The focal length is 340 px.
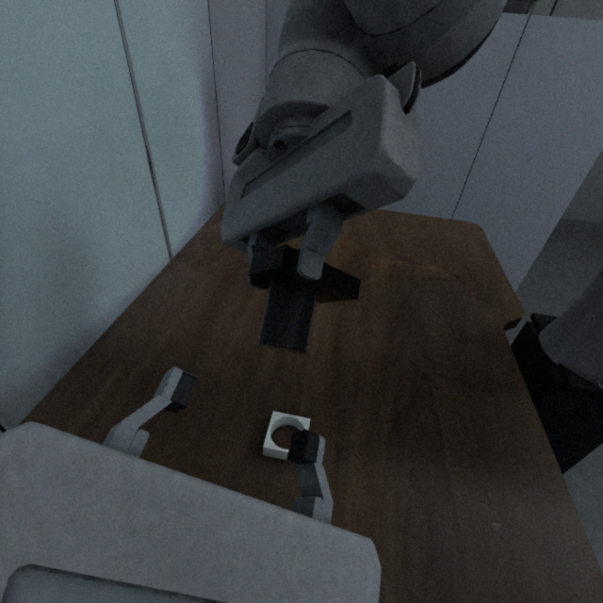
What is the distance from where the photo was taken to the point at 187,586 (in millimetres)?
133

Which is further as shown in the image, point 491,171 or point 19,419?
point 491,171

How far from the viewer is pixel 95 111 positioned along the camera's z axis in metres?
0.450

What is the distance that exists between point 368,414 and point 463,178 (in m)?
1.198

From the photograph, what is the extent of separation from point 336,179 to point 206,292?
466 millimetres

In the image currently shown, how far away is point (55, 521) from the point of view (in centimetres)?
11.7

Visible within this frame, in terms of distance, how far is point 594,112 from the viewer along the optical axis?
111.1 cm

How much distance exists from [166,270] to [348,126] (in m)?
0.541

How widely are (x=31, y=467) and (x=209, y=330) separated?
1.410 ft

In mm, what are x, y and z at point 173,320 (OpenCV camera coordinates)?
(-211, 32, 556)

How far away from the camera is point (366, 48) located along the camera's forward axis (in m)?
0.252

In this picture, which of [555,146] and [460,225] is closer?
[460,225]

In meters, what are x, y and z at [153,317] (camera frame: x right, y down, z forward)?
(-0.246, 0.027, 0.558)

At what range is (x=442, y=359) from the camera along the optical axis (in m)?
0.531

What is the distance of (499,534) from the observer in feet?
1.140

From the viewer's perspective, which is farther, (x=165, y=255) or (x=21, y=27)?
(x=165, y=255)

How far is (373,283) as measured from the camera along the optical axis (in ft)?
2.226

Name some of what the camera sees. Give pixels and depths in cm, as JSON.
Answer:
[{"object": "dark grey peg", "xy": [282, 298], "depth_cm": 23.9}]
